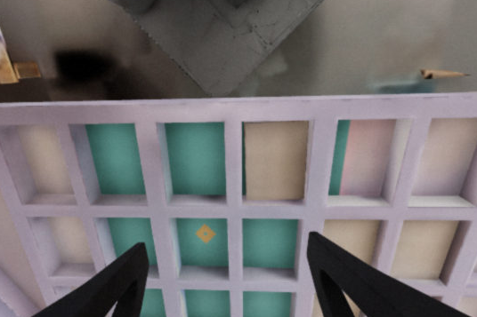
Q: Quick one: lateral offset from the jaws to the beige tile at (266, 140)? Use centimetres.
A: 2.5 cm right
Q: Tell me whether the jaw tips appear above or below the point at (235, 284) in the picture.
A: above
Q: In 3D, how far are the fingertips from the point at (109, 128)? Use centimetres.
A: about 11.1 cm
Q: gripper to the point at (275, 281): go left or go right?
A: right
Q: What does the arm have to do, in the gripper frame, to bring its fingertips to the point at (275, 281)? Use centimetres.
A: 3.8 cm right; 7.8 cm down; 4.6 cm forward
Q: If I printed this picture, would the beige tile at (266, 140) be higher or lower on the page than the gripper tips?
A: higher
